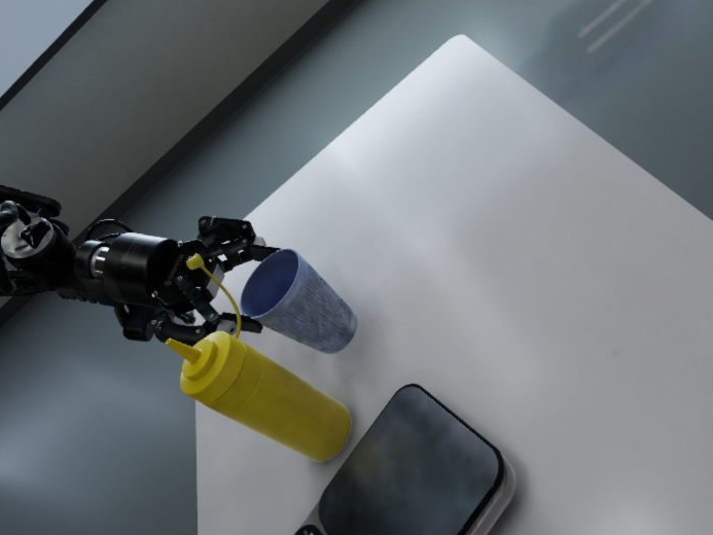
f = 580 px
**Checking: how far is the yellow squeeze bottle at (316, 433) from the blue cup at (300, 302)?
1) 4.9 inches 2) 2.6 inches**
1

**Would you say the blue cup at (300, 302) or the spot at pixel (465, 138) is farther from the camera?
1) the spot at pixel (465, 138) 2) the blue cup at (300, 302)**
1

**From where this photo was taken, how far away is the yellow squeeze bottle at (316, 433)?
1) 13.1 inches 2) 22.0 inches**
2

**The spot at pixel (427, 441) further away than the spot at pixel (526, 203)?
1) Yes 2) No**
2

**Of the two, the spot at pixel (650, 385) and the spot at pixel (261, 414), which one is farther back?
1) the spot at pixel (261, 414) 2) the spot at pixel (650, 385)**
1

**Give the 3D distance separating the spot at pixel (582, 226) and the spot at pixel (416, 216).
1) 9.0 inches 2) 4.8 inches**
1

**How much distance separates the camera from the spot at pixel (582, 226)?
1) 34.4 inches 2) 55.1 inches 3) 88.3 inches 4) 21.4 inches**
4

